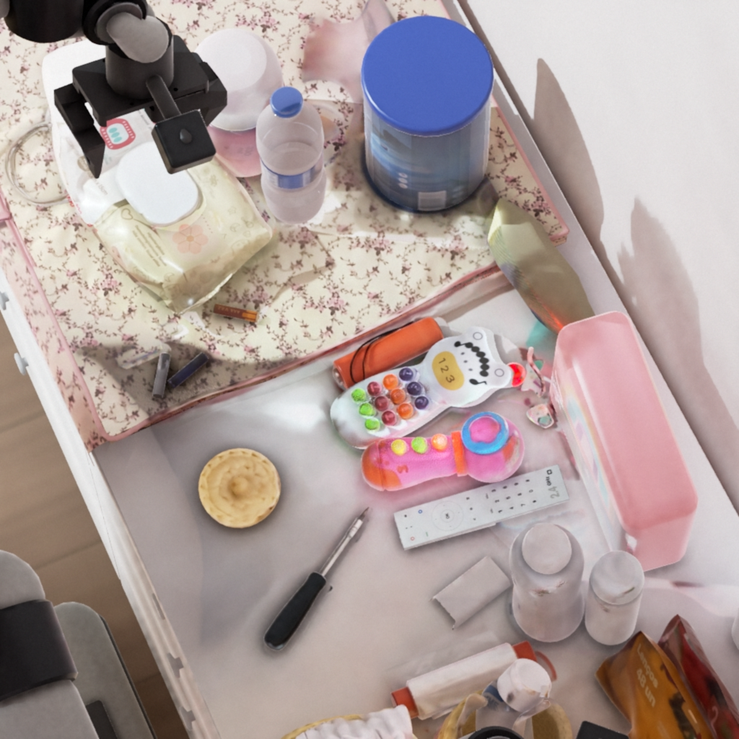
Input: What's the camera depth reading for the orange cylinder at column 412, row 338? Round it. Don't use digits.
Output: Two hundred sixty centimetres
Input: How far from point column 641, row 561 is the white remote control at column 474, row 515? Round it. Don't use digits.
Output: Sixteen centimetres
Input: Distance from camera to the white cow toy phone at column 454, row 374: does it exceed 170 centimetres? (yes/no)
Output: Yes
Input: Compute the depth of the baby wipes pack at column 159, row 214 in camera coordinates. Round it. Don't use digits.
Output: Two hundred sixty centimetres
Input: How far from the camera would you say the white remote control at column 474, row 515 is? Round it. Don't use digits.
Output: Two hundred fifty-three centimetres
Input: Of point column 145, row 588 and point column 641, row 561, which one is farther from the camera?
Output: Point column 145, row 588
